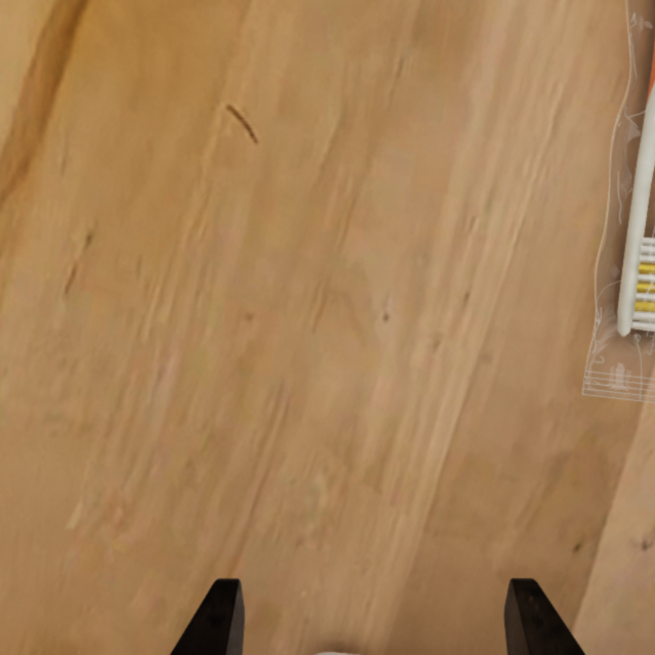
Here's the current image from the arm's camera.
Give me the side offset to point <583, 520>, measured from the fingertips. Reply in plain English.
Laterally, point <583, 520> lies away from the gripper tips by 61 mm right.

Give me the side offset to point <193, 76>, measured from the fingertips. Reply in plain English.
Laterally, point <193, 76> lies away from the gripper tips by 50 mm left.

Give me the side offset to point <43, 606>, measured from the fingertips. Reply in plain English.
Laterally, point <43, 606> lies away from the gripper tips by 92 mm left.

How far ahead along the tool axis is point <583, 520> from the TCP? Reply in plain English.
The approach depth from the fingertips to point <583, 520> is about 73 mm.

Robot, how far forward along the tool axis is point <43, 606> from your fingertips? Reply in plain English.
In the gripper's forward direction, the gap from the tips to point <43, 606> measures 61 mm.

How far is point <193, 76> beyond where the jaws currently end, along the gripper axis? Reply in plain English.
Along the tool axis, point <193, 76> sits beyond the tool tip by 160 mm.

